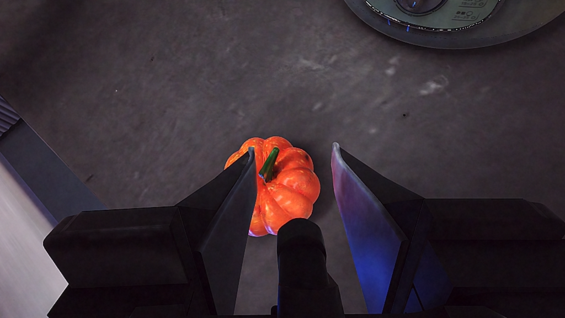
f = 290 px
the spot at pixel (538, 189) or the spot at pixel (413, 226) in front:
the spot at pixel (413, 226)
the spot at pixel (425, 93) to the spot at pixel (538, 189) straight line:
12.2 cm
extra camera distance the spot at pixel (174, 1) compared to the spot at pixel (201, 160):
9.4 cm
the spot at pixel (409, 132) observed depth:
26.8 cm
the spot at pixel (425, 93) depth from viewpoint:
28.1 cm
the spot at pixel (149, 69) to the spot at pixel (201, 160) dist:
14.5 cm
